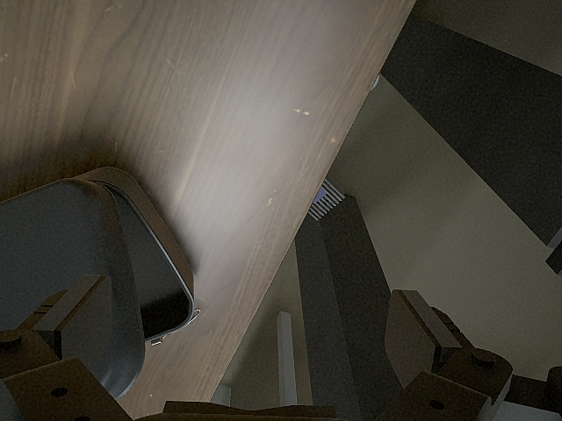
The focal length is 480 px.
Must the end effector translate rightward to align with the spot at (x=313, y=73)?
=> Yes.
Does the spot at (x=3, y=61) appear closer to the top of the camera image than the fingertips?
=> Yes.
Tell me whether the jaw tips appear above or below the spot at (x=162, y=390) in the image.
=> Above.
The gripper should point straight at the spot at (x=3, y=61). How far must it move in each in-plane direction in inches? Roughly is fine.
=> 7 inches to the left and 3 inches up.
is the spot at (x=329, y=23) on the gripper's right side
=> Yes.
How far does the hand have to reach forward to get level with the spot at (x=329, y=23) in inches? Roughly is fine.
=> About 9 inches.
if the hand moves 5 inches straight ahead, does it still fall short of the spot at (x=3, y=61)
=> Yes.
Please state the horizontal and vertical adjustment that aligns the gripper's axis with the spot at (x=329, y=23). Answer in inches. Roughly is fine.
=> 2 inches to the right and 5 inches up.
